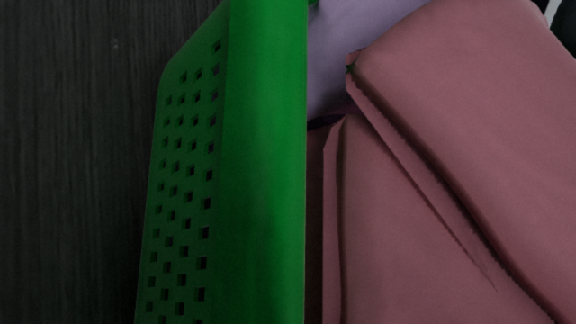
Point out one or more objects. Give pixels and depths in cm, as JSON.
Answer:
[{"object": "green basket", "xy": [273, 49], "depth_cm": 9.0}]

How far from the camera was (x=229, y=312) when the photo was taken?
78 mm

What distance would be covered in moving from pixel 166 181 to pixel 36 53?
0.059 metres

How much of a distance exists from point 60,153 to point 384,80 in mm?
111

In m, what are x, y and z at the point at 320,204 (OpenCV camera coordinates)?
(0.009, 0.011, 0.128)

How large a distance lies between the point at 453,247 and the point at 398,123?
30mm

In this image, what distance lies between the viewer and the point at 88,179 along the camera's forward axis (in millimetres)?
162

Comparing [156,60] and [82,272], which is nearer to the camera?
[82,272]

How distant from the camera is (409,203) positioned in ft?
0.343

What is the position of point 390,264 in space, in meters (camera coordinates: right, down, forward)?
(0.021, 0.021, 0.101)

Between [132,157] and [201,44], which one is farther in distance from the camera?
[132,157]

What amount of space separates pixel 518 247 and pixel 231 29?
0.073 metres

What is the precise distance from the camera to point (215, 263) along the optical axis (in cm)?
8.2

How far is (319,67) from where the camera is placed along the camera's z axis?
131 millimetres

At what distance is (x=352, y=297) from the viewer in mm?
102

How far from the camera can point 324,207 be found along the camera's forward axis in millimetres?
110

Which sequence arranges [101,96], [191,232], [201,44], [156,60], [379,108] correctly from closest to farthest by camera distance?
1. [379,108]
2. [191,232]
3. [201,44]
4. [101,96]
5. [156,60]

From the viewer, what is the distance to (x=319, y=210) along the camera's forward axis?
0.127 m
